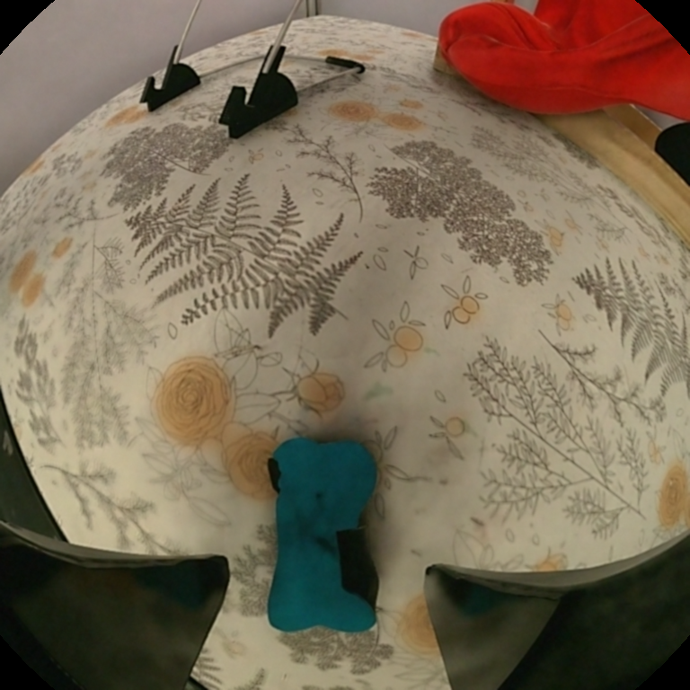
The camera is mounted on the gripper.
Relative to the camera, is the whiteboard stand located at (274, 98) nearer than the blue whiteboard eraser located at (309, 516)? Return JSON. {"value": false}
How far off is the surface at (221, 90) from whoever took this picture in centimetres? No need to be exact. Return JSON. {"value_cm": 22}
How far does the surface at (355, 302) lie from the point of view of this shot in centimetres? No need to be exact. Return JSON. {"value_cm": 14}
